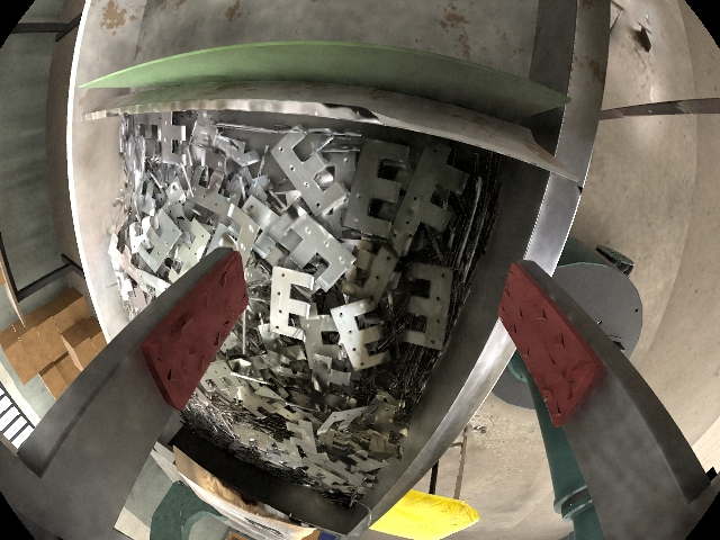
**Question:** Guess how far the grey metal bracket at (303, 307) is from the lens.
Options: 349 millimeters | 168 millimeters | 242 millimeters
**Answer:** 349 millimeters

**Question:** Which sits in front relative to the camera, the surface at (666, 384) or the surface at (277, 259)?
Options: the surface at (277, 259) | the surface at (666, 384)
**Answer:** the surface at (277, 259)

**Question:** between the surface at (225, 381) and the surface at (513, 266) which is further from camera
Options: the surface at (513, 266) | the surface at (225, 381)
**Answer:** the surface at (225, 381)

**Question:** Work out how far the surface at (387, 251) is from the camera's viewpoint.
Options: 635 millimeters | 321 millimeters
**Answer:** 321 millimeters

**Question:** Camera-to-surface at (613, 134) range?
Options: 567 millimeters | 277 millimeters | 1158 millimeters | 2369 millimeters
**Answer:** 567 millimeters

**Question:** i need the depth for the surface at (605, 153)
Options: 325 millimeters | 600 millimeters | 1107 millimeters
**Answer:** 600 millimeters

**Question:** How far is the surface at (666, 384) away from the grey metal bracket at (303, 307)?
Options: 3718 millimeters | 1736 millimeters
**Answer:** 1736 millimeters

